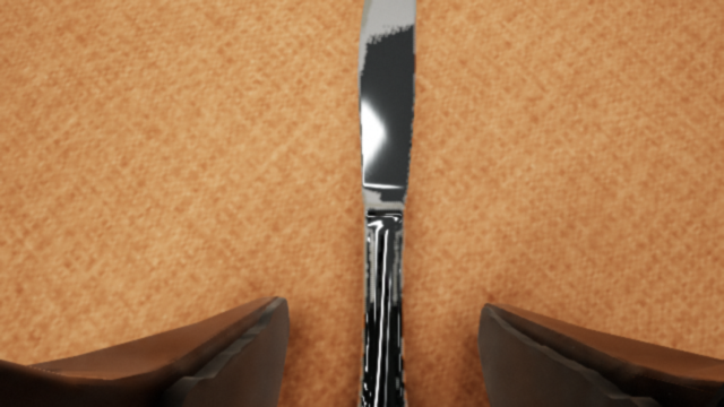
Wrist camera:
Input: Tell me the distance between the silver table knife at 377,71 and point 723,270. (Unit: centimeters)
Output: 10.8cm
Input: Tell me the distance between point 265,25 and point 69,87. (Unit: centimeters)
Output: 5.8cm
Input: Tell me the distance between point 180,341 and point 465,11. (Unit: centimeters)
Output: 12.5cm
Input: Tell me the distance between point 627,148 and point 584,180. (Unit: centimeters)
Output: 1.6cm
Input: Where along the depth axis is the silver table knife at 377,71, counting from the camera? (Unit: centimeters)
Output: 14.5cm
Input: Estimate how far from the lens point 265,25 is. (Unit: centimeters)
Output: 15.0cm
